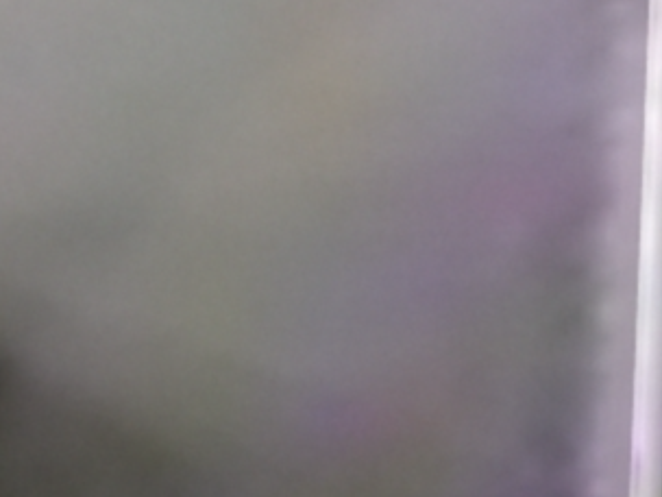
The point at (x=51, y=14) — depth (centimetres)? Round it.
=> The point at (x=51, y=14) sits about 12 centimetres away.
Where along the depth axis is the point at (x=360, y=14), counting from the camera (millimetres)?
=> The depth is 119 millimetres.
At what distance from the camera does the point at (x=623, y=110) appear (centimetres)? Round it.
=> It's 12 centimetres away.
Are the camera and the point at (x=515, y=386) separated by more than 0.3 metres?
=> no
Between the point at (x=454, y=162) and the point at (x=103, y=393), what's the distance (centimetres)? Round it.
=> Roughly 4 centimetres in a straight line.
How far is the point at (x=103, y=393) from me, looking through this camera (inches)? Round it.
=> Maybe 5 inches.
